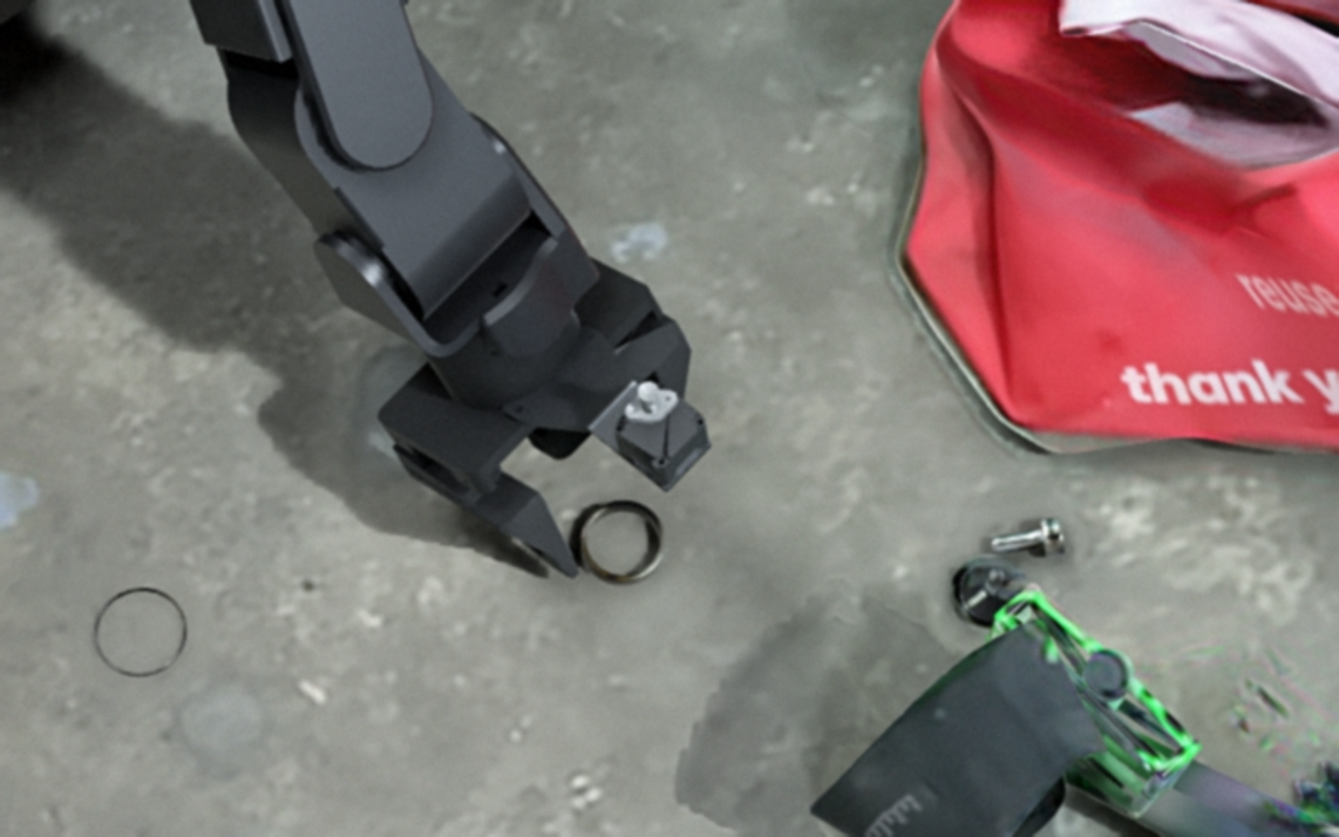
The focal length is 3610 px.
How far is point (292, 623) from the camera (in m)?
1.450
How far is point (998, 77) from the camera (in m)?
1.419
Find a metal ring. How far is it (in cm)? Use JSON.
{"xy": [630, 504], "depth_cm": 146.1}
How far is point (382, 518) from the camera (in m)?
1.467
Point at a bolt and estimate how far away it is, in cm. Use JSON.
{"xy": [1053, 525], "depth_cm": 145.3}
